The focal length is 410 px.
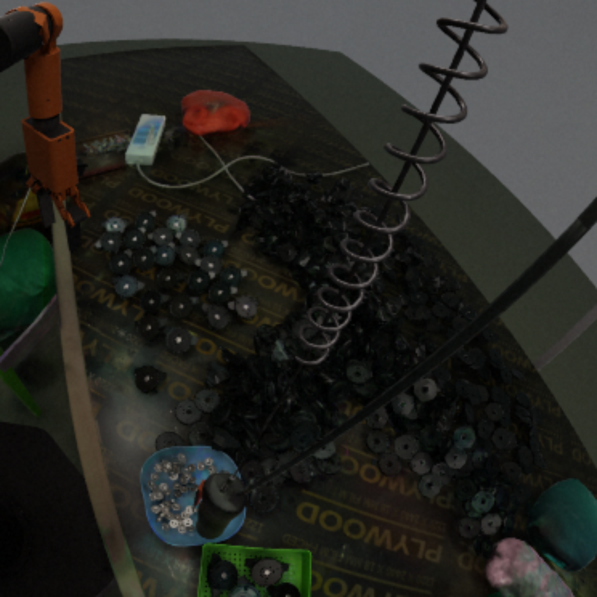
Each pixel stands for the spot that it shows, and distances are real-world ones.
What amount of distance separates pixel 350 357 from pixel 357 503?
0.261 m

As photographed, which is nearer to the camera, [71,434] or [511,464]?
[511,464]

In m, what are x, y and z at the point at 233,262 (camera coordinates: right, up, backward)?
(-0.133, 0.074, -0.840)

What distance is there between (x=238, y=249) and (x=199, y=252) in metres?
0.088

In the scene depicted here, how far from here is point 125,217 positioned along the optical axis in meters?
0.838

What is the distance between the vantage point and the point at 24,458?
727 mm

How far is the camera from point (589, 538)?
56.9 cm

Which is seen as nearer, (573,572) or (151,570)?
(151,570)

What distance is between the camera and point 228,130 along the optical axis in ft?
3.754

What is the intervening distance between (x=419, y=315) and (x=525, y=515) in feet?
1.547

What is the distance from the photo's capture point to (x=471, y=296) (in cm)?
99.3

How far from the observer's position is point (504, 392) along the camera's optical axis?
0.801 m

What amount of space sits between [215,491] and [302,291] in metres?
0.562

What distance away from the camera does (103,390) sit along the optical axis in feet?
1.932

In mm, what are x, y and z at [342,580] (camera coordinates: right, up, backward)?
(74, -409, -506)

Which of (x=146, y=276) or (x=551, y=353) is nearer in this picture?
(x=146, y=276)

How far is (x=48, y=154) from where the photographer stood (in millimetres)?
412
